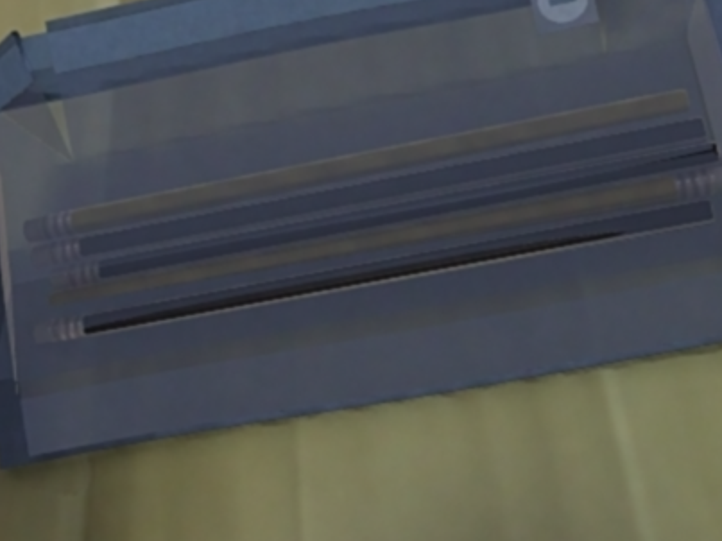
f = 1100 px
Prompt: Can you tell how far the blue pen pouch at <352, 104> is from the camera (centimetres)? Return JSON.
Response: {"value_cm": 29.4}

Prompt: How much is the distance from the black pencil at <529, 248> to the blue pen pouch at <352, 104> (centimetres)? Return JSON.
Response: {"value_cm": 6.1}

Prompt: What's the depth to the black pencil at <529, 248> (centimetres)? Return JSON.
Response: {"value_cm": 29.0}

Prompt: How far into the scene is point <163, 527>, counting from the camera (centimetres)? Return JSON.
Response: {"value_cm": 30.3}

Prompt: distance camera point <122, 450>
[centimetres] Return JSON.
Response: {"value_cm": 31.7}

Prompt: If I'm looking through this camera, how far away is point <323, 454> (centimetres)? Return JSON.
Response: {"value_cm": 30.1}

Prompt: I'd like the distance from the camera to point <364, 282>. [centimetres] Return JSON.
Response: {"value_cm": 29.9}

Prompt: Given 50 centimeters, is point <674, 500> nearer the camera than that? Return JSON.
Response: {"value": true}

